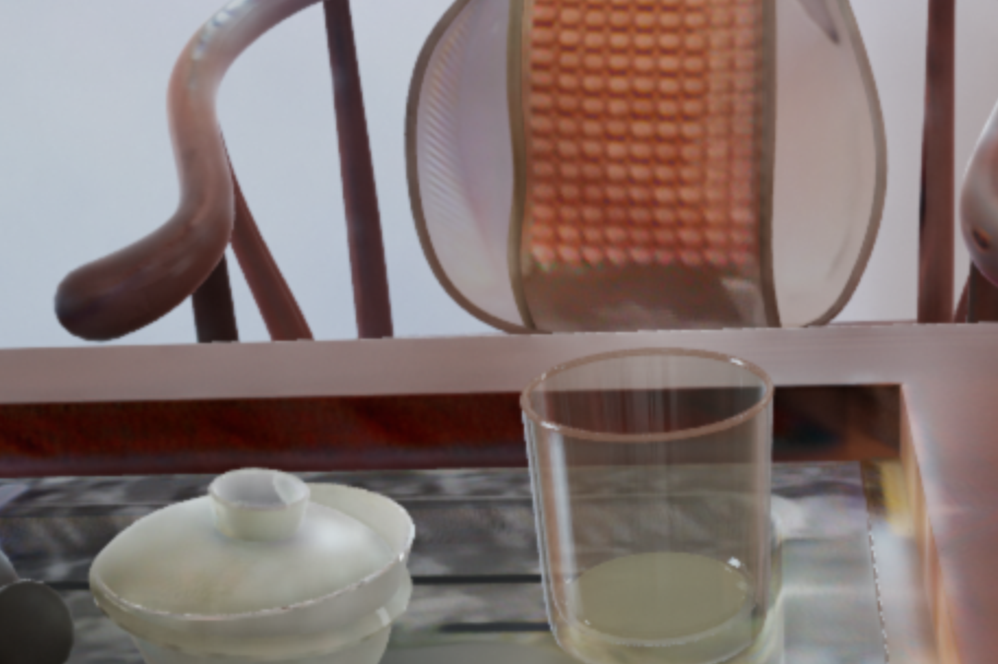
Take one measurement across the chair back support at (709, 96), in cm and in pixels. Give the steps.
Actual size ~ 39.5 cm
Endpoints: (406, 96), (880, 96)
Apparent size = 880 - 406 = 474 px
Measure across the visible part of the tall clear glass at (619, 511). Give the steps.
Actual size ~ 7.3 cm
Endpoints: (535, 511), (770, 511)
Apparent size = 770 - 535 = 235 px
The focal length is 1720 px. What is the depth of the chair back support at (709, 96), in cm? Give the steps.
Distance = focal length * actual size / apparent size = 1720 * 39.5 / 474 = 143.3 cm
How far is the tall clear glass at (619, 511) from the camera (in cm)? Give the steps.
Distance = focal length * actual size / apparent size = 1720 * 7.3 / 235 = 53.4 cm
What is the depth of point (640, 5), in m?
1.459
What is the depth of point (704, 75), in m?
1.456
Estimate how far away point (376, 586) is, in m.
0.490
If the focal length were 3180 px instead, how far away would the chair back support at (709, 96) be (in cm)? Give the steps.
Distance = focal length * actual size / apparent size = 3180 * 39.5 / 474 = 265.0 cm
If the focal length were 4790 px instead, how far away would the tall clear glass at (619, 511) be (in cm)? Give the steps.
Distance = focal length * actual size / apparent size = 4790 * 7.3 / 235 = 148.8 cm
